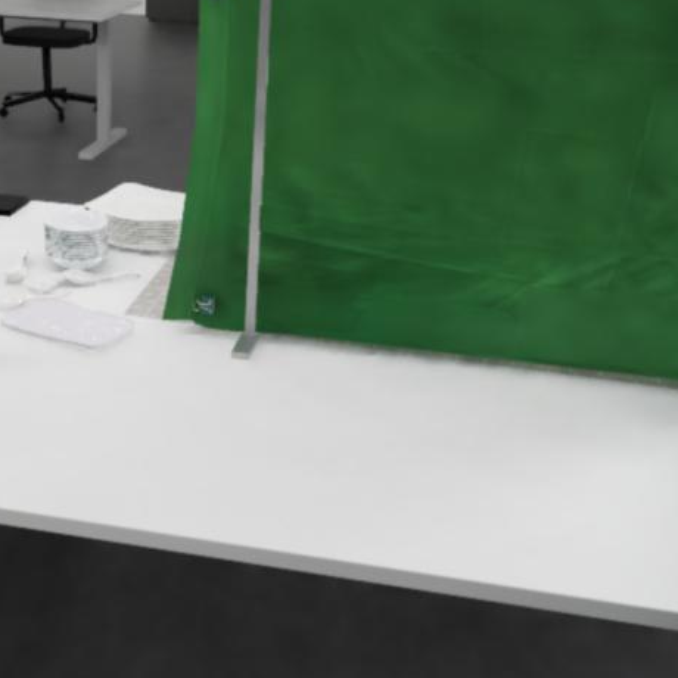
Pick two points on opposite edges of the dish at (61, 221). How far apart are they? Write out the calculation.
True span: about 12.7 cm
Edge pixels: (44, 218), (105, 224)
Apparent span = sqrt((105 - 44)^2 + (224 - 218)^2) = 61 px
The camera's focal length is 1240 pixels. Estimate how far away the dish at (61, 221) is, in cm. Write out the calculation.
Depth = focal length * true span / apparent span = 1240 * 12.7 / 61 = 258.2 cm
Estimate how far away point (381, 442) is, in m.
1.824
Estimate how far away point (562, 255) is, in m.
2.034
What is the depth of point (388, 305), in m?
2.128
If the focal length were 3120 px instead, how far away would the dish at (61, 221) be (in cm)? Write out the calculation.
Depth = focal length * true span / apparent span = 3120 * 12.7 / 61 = 649.6 cm
